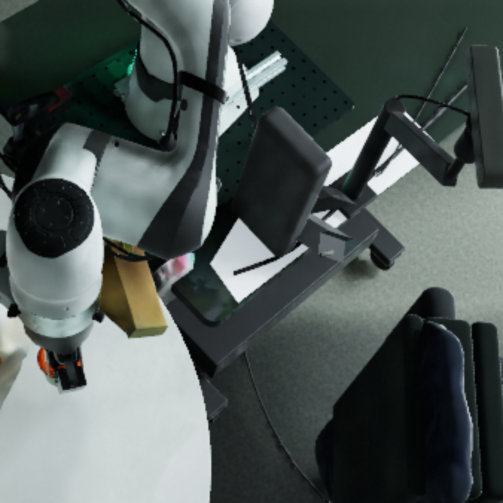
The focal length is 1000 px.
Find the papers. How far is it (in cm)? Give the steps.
Position in the image: (243, 244)
Edge pixels: (233, 224), (272, 275)
Size in pixels = √((272 - 233)² + (275 - 224)²) = 64 px
Physical size ≈ 10.1 cm
Distance from the camera = focal length × physical size / size in pixels = 1000 × 10.1 / 64 = 157.8 cm
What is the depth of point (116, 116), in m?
1.570
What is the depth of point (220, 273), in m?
1.527
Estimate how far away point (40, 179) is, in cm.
88.1
